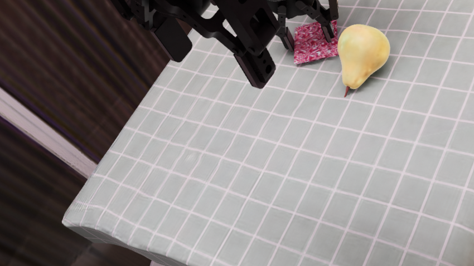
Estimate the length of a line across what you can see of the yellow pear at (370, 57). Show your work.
Actual size: about 6.7 cm
Opposite edges: (341, 62), (389, 55)
Apparent size = sqrt((389 - 341)^2 + (62 - 55)^2) = 49 px
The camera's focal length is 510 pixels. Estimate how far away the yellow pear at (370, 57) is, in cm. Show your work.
Distance from the camera = focal length * actual size / apparent size = 510 * 6.7 / 49 = 69.7 cm
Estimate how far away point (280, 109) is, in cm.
77.5
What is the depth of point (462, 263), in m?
0.558
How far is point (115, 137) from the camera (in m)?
1.107
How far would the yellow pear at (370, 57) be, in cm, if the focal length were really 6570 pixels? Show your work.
Distance from the camera = focal length * actual size / apparent size = 6570 * 6.7 / 49 = 898.3 cm
